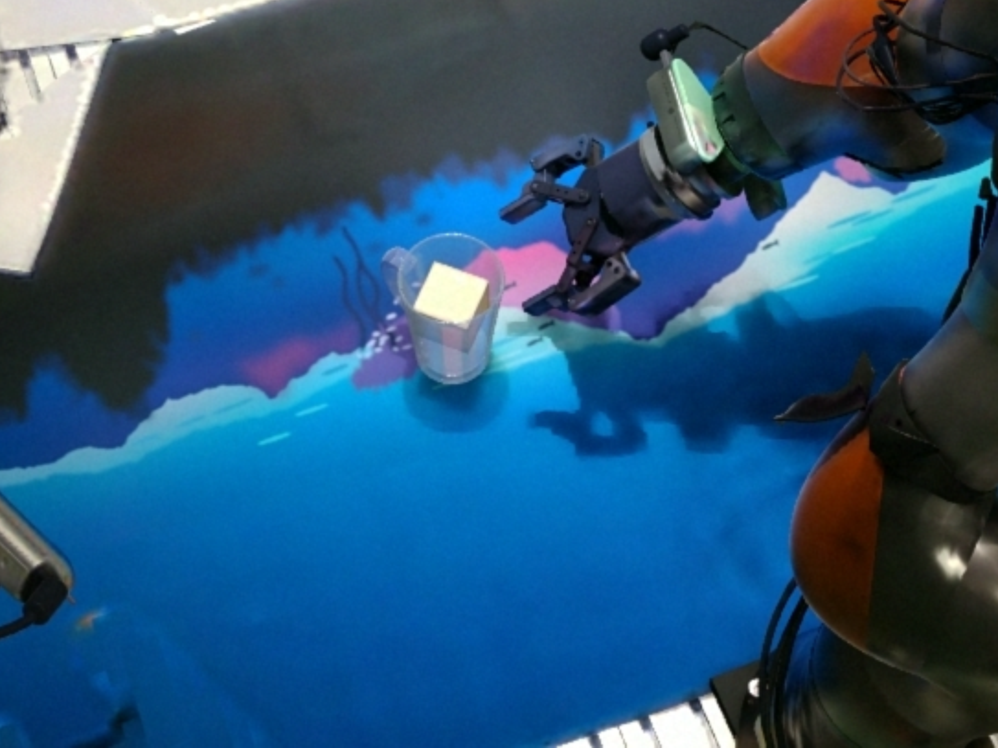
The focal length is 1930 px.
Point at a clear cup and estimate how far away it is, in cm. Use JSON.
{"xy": [460, 353], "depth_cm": 166.4}
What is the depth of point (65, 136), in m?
1.842
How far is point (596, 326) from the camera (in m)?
1.757
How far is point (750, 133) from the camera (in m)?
1.469
